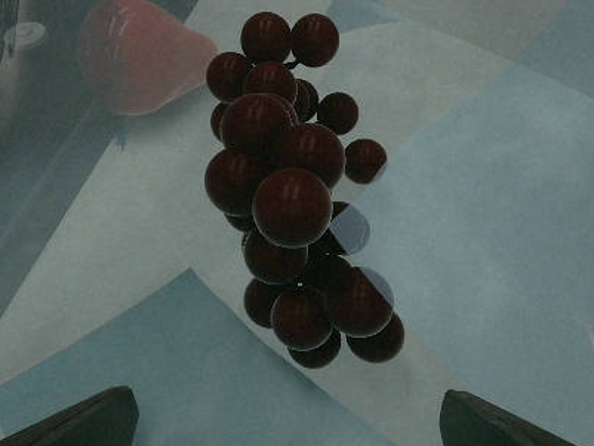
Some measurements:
Given the dark red fake grapes @ 245,182 and point 304,110, return the one farther from the camera. -> point 304,110
How far off is point 276,45 from whoever took this picture? (in centimeters) Leave out the unit. -> 16.6
I want the one farther from the camera, point 329,396 or point 310,145. -> point 329,396
How far are the dark red fake grapes @ 245,182 and point 114,406 from each other? (in centimeters) Leave out the unit. -> 6.2
Please tell me the depth of point 299,194 as seen from the camera. (in centimeters) Leave out the unit. -> 10.1
Estimate depth: point 114,406. (in centimeters) Leave out the unit. -> 9.8
